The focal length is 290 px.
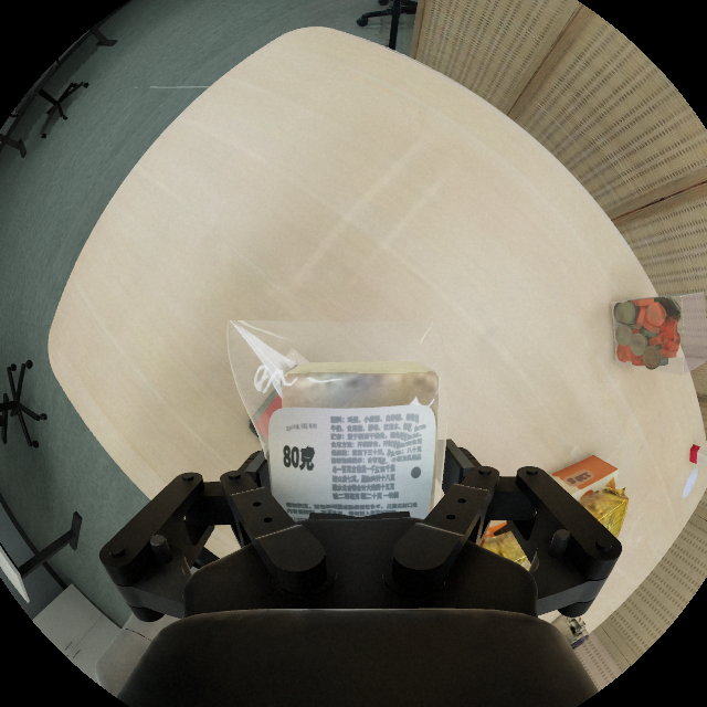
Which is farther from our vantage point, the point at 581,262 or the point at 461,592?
the point at 581,262

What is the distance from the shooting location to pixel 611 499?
193 millimetres

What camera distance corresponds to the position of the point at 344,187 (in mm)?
259

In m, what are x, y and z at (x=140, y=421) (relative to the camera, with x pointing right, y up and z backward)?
(-0.263, -0.084, -0.282)

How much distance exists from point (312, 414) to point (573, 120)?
3.354ft

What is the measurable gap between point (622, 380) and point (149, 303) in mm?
603

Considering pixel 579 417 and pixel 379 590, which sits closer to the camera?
pixel 379 590

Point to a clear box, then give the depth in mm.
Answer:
[637,338], 219 mm

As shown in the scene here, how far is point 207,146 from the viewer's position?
0.841ft

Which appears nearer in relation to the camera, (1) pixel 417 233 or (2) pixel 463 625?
(2) pixel 463 625

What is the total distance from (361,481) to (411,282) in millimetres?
205

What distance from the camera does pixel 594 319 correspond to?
0.262 m

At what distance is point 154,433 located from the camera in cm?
28.2

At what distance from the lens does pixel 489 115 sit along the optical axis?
246 millimetres

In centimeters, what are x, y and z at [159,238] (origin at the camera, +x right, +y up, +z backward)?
(-22.7, 13.5, -26.5)

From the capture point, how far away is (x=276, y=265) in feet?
0.873

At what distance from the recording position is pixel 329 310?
0.880ft

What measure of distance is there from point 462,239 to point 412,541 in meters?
0.277
